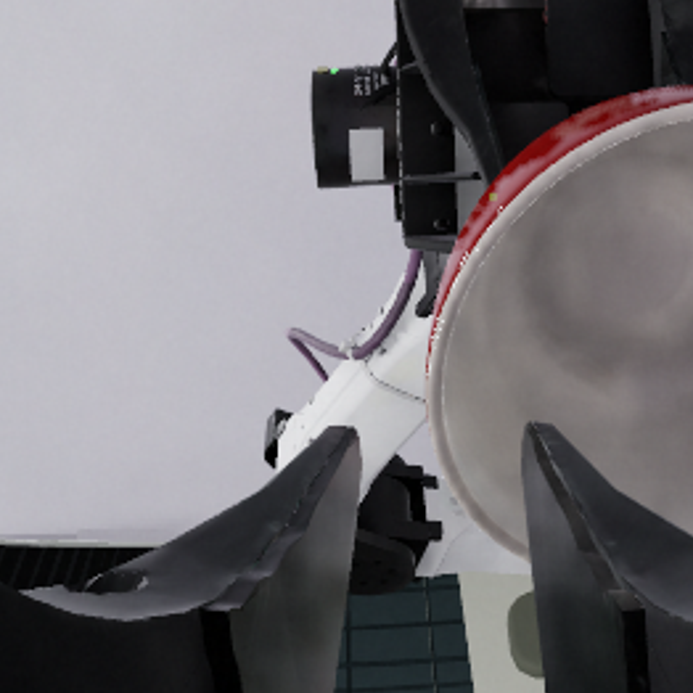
Question: Find the depth of the point at column 197, row 546. Answer in a sentence.
Answer: Its depth is about 9.0 centimeters.

Question: Find the depth of the point at column 329, row 673. Answer in a sentence.
Answer: Its depth is about 12.1 centimeters.

Question: Find the depth of the point at column 334, row 406. Answer in a sentence.
Answer: Its depth is about 48.9 centimeters.

